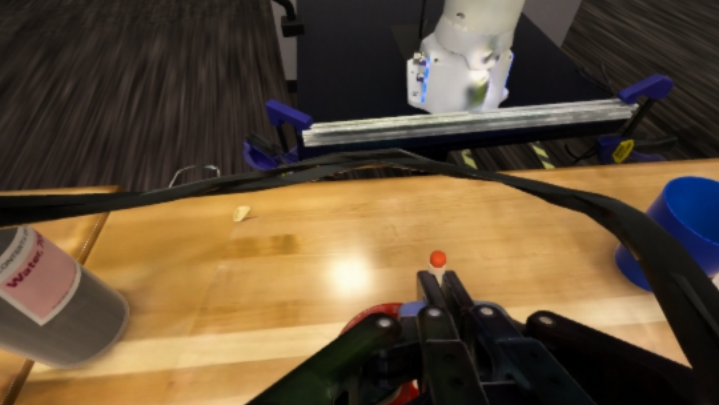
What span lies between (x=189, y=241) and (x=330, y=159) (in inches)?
12.08

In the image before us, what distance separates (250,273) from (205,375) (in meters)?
0.10

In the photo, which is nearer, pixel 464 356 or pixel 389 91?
pixel 464 356

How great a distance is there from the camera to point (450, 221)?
385mm

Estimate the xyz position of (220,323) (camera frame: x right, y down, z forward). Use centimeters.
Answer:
(-12.9, 11.2, 31.6)

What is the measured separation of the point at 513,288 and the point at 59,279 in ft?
1.24

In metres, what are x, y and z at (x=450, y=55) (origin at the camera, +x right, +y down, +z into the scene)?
(0.140, -0.223, 0.509)

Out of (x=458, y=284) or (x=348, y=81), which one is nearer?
(x=458, y=284)

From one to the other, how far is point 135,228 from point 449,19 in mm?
492

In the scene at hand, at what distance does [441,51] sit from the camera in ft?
1.71

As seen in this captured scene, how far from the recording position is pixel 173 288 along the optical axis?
34.0 cm

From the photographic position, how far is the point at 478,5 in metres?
0.44

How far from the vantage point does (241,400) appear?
27.5 centimetres

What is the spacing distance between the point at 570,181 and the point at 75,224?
0.60 meters

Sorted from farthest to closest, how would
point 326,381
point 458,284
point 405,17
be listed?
point 405,17
point 458,284
point 326,381

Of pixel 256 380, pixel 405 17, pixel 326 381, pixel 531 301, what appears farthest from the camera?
pixel 405 17

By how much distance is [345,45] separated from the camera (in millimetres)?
749

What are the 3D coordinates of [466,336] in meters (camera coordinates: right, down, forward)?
(0.040, 0.050, 0.123)

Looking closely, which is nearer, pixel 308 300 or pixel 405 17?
pixel 308 300

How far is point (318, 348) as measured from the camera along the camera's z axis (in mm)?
299

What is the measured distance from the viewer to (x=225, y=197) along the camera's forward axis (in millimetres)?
416

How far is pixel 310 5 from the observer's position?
89.3cm

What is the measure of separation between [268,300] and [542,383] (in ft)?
0.95
